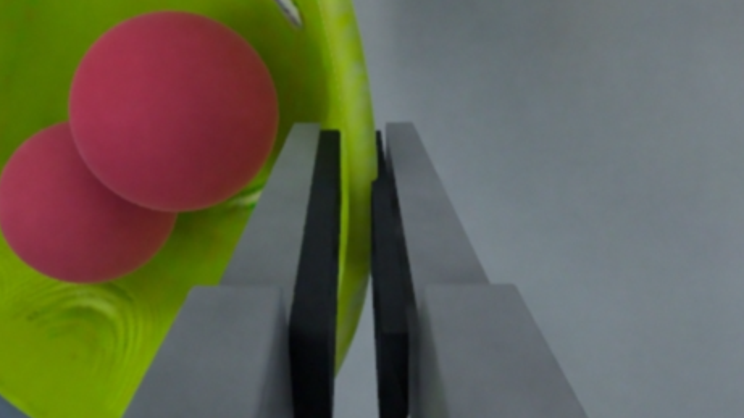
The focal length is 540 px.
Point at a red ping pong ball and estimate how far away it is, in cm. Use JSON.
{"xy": [134, 97], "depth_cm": 8.8}
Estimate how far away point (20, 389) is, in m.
0.131
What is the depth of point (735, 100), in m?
0.184
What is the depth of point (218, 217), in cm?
13.9
